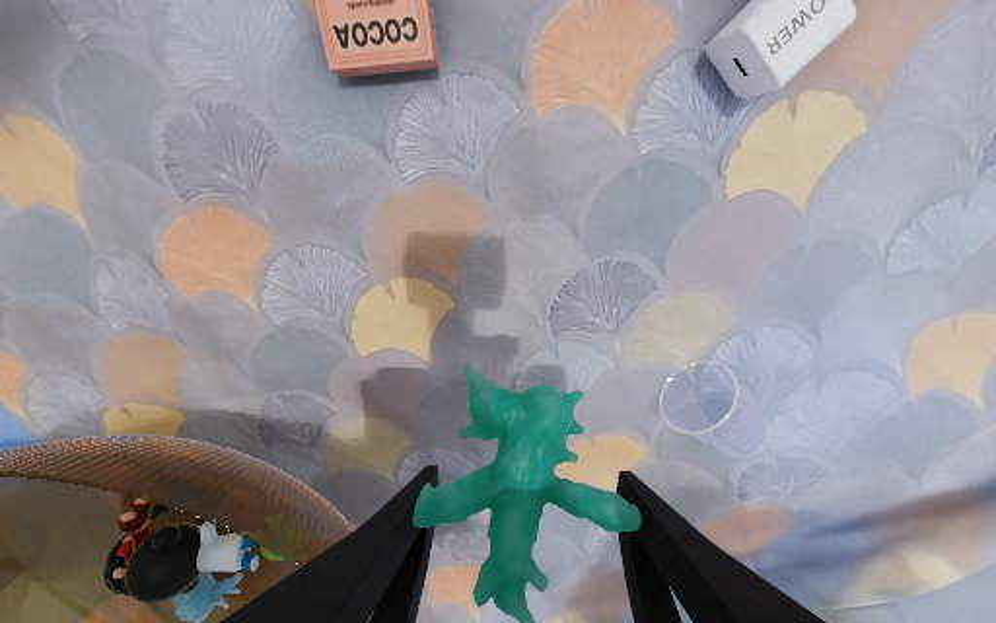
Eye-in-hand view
forward distance from the jaw tips along the approach axis to the white charger = 7.5 cm
the clear plastic cup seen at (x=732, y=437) lateral side relative to the gripper = Right
alignment offset from the gripper's centerline to the white charger = Right 7.5 cm and up 12.3 cm
fingertip approach distance the clear plastic cup = 6.8 cm
